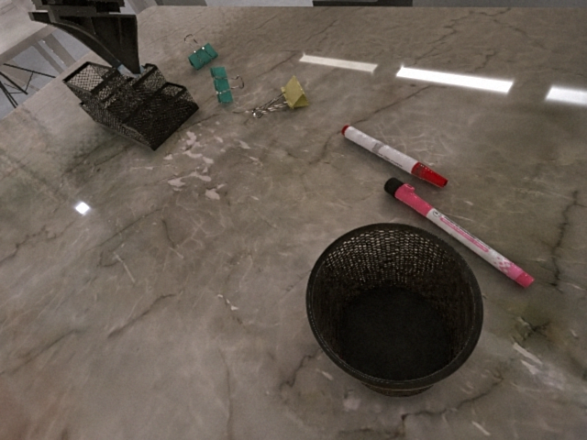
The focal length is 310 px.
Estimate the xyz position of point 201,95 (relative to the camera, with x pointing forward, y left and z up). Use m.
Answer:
(0.526, 0.156, 0.211)

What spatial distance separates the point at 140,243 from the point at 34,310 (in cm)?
14.3

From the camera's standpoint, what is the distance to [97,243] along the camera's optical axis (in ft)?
1.301

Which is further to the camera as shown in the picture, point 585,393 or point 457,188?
point 457,188

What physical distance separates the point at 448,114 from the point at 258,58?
345 millimetres

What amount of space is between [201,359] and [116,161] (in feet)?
1.185

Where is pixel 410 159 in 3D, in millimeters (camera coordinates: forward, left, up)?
(313, -118, 62)

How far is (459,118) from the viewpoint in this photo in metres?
0.342

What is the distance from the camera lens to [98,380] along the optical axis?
29.2 centimetres

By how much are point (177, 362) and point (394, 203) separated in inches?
9.91

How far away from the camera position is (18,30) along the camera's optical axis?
45.62 inches

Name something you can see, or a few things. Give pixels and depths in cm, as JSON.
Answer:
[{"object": "black mesh pen cup", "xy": [395, 328], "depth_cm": 24.2}, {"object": "black mesh desk organizer", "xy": [147, 110], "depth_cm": 49.2}, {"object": "pink white marker", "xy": [510, 270], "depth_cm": 23.6}]

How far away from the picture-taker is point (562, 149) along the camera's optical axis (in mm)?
287

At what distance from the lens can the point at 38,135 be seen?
2.042ft

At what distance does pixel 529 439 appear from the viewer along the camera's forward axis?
19.0 centimetres

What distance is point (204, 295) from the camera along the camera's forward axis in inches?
12.19

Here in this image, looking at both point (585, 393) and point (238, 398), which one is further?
point (238, 398)

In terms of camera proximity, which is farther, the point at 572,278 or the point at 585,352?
the point at 572,278
